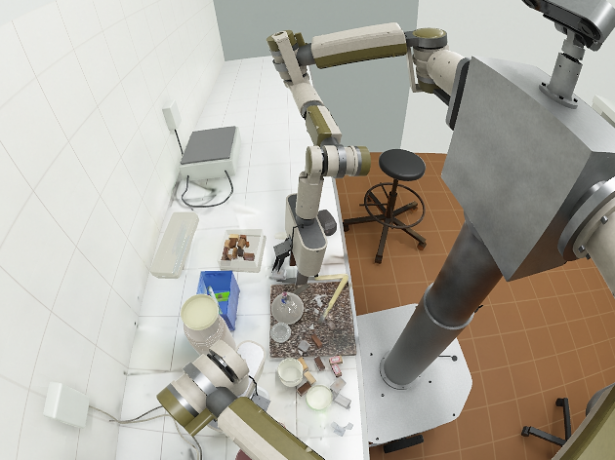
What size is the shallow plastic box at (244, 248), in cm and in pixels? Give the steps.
Physical span ~ 12.5 cm
Edge pixels: (220, 248), (261, 248)
Span in pixels = 261 - 220 = 41 px
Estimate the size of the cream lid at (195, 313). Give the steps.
Physical span ~ 8.3 cm
Edge pixels: (182, 320), (216, 303)
Span in pixels = sqrt((216 - 182)**2 + (320 - 303)**2) = 38 px
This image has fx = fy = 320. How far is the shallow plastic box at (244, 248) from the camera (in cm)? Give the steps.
Distance = focal length * physical span / span in pixels = 320 * 12.5 / 41 = 97.6 cm
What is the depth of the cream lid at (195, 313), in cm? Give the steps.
Distance = focal length * physical span / span in pixels = 320 * 8.3 / 38 = 69.9 cm
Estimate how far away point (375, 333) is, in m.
1.367
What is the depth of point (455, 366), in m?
1.226
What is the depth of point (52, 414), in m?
0.435
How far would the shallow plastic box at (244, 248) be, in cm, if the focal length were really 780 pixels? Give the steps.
Distance = focal length * physical span / span in pixels = 780 * 12.5 / 41 = 237.8 cm
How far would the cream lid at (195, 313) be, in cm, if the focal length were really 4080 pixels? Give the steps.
Distance = focal length * physical span / span in pixels = 4080 * 8.3 / 38 = 891.2 cm
